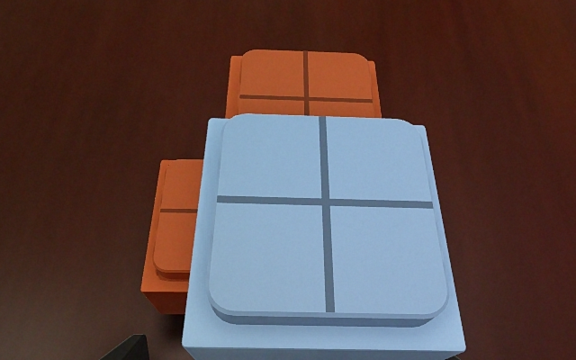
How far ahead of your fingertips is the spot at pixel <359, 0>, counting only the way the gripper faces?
13.0 cm
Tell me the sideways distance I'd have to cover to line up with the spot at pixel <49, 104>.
left: 8.1 cm
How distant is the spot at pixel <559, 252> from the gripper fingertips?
9.7 cm
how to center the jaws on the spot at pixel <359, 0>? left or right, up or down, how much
right: 3.9 cm; up: 7.7 cm
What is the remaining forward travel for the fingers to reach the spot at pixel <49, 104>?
8.0 cm
